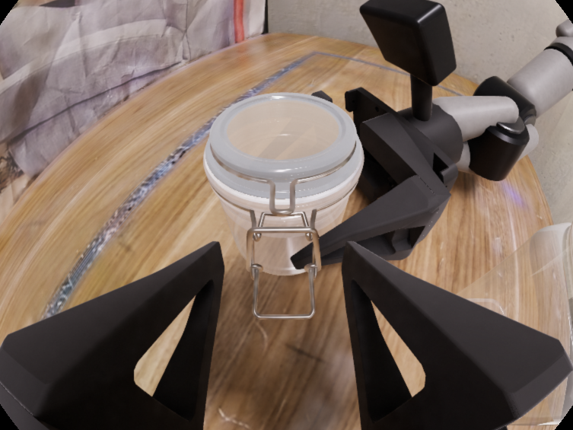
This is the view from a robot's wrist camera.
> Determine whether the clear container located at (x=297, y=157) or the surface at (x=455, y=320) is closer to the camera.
The surface at (x=455, y=320).
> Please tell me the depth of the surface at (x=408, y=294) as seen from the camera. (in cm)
It's about 4.1 cm away.
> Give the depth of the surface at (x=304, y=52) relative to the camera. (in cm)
Close to 46.4 cm.
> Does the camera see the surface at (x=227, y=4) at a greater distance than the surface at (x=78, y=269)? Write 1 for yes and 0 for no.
1
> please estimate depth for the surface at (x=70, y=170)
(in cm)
Estimated at 23.3 cm.
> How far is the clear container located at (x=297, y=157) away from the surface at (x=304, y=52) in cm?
Somewhere around 52.0 cm.
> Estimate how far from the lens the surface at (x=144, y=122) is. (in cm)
The camera is 28.4 cm from the surface at (x=144, y=122).
